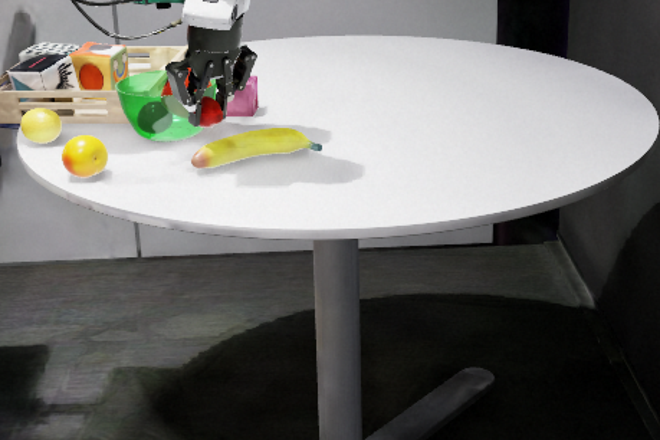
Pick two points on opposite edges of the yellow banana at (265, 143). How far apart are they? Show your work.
Actual span ≈ 16.8 cm
Edges: (192, 155), (306, 137)
Span in the image = √((306 - 192)² + (155 - 137)²) = 115 px
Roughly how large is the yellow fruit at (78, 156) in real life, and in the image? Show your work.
Actual span ≈ 6.1 cm
Edges: (61, 156), (107, 156)
Span in the image = 107 - 61 = 46 px
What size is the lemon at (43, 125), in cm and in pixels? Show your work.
Actual span ≈ 6.0 cm
Edges: (20, 125), (61, 125)
Span in the image = 61 - 20 = 41 px
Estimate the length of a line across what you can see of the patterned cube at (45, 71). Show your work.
Actual span ≈ 10.9 cm
Edges: (7, 71), (75, 71)
Span in the image = 75 - 7 = 68 px
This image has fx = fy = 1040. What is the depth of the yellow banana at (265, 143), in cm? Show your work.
Depth = focal length × actual span / span in the image = 1040 × 16.8 / 115 = 151.9 cm
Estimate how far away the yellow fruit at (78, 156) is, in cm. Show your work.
Depth = focal length × actual span / span in the image = 1040 × 6.1 / 46 = 137.9 cm
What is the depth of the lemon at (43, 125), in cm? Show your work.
Depth = focal length × actual span / span in the image = 1040 × 6.0 / 41 = 152.2 cm
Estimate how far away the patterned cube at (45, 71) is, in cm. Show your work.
Depth = focal length × actual span / span in the image = 1040 × 10.9 / 68 = 166.7 cm
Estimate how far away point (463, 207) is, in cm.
127.5
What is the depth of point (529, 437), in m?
2.074
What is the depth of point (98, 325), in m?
2.575
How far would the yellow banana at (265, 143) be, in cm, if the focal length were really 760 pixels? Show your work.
Depth = focal length × actual span / span in the image = 760 × 16.8 / 115 = 111.0 cm
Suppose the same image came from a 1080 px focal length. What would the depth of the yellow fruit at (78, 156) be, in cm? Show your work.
Depth = focal length × actual span / span in the image = 1080 × 6.1 / 46 = 143.2 cm
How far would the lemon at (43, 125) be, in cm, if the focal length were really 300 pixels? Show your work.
Depth = focal length × actual span / span in the image = 300 × 6.0 / 41 = 43.9 cm
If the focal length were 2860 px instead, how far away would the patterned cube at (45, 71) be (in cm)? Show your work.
Depth = focal length × actual span / span in the image = 2860 × 10.9 / 68 = 458.4 cm
